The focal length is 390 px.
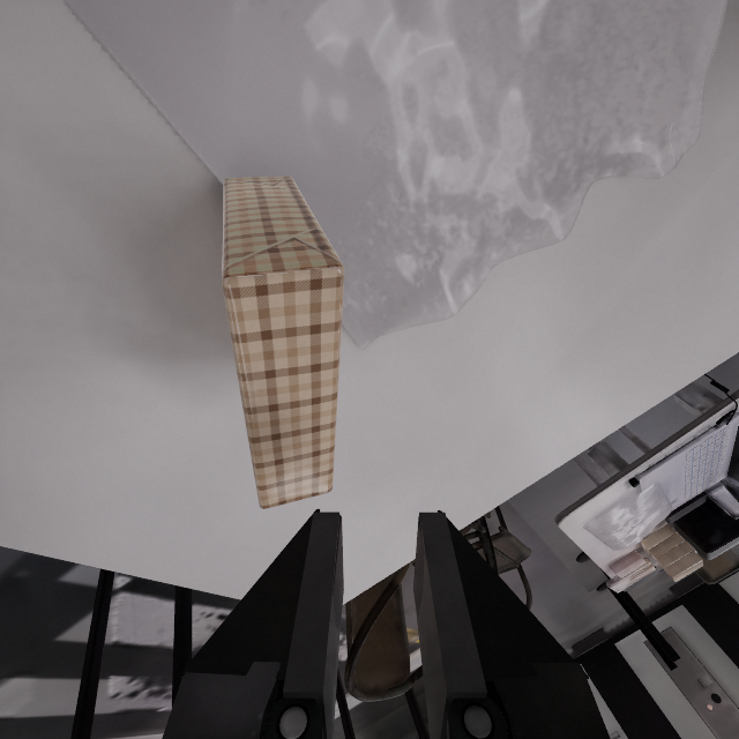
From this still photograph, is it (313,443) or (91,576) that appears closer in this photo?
(313,443)

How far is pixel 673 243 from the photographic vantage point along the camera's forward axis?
30.4 cm

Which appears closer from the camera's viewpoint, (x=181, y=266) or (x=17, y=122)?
(x=17, y=122)

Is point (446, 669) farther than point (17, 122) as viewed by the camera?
No

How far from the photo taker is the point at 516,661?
0.06 m

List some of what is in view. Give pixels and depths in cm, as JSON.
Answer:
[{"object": "white charger", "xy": [718, 491], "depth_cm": 110.5}, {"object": "laptop", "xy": [714, 467], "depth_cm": 100.3}, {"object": "bigger plaid box", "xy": [291, 380], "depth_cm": 12.0}, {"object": "beige rectangular block", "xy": [695, 560], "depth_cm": 116.8}]

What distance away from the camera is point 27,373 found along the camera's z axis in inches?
7.79

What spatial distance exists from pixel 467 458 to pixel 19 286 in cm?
35.8

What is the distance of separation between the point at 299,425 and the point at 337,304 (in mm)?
48

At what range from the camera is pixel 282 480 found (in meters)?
0.15

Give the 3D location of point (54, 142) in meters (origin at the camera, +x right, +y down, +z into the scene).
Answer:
(-0.119, -0.086, 0.149)

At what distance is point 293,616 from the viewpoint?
0.229 ft

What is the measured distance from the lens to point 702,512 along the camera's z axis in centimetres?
117.1

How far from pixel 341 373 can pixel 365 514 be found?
18.9cm

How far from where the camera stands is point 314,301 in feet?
0.34

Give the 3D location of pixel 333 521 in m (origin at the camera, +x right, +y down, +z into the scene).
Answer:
(-0.008, 0.034, 0.089)

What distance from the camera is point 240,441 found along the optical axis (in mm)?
276

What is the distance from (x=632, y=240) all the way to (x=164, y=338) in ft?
1.05
